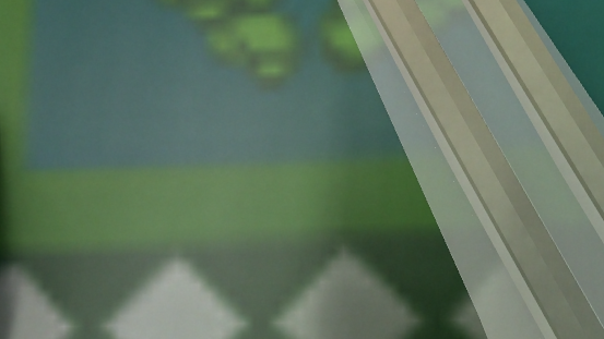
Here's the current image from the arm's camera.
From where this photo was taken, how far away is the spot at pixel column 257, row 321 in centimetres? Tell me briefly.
Approximately 4.7 cm.
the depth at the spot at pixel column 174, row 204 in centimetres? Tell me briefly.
About 5.0 cm.
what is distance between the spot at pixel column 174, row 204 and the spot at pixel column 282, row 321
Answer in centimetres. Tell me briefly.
Looks like 1.2 cm.
